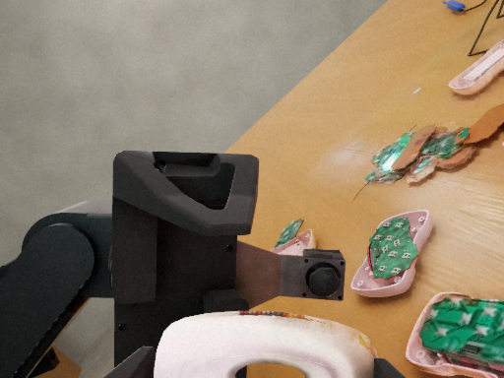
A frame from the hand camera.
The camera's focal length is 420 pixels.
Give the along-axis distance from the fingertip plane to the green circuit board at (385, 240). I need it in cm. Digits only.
24.8
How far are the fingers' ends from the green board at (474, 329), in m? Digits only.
0.184
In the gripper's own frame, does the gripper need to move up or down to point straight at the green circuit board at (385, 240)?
down
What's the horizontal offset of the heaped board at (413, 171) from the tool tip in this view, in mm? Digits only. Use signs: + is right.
+153
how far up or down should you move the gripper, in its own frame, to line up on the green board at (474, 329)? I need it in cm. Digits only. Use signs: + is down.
+7.9
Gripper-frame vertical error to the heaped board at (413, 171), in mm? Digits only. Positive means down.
+64
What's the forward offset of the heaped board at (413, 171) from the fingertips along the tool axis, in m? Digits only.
0.348
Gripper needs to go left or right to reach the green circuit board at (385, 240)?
right
